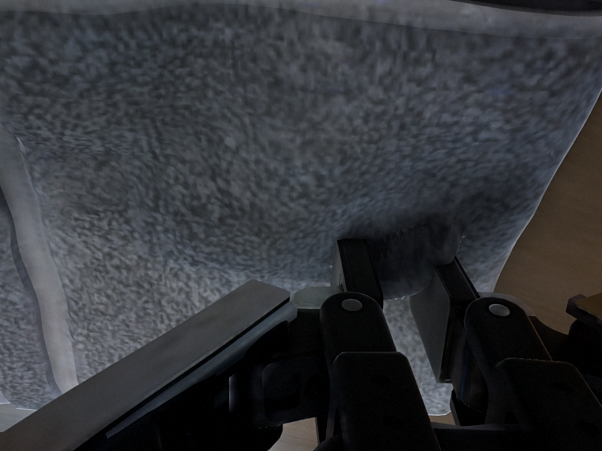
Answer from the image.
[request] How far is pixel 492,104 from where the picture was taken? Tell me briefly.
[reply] Maybe 121 millimeters.
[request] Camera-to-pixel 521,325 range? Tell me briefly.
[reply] The camera is 119 millimeters from pixel 521,325.
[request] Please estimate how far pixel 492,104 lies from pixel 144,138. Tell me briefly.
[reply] 74 millimeters
